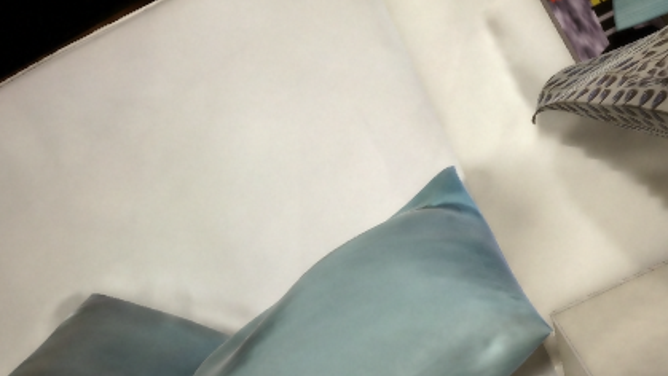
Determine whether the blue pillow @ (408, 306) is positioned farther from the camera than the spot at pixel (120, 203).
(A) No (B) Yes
(A)
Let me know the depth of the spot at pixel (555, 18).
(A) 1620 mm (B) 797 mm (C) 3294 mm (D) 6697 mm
(B)
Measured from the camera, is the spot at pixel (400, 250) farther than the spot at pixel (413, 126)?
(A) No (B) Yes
(A)
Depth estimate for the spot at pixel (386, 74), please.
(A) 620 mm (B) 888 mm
(B)
